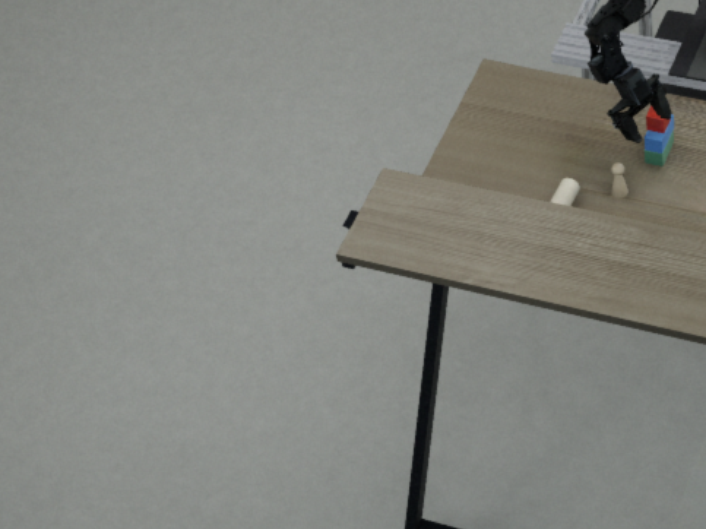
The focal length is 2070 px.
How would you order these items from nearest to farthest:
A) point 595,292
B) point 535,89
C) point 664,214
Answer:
point 595,292 < point 664,214 < point 535,89

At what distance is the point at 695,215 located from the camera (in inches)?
122.79

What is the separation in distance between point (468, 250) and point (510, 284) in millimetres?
91

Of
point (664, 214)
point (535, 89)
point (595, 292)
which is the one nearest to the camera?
point (595, 292)

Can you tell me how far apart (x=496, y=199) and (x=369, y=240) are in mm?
196

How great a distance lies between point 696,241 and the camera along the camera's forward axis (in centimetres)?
290.8

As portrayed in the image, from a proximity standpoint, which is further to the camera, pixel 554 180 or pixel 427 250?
pixel 554 180

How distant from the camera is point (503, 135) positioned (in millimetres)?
3289

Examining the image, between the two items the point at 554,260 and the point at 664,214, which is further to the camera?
the point at 664,214

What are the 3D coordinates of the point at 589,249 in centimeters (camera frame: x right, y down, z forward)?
(33.5, -2.2, 292.8)

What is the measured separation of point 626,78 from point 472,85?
1.382 feet

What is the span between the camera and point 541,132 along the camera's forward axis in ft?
10.766

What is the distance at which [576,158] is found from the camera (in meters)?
3.232

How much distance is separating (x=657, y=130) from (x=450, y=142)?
33.7cm

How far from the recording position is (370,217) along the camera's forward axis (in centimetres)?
303.0

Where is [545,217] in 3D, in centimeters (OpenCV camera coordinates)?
(27.8, -6.8, 298.0)

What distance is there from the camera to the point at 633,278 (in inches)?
113.41

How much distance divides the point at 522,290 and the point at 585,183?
0.361 m

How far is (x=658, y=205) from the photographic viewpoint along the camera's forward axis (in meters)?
3.143

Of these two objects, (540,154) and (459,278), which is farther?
(540,154)

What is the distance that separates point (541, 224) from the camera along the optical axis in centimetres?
297.2

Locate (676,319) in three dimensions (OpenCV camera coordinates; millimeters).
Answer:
(441, 75, 2822)

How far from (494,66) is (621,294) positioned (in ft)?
2.167
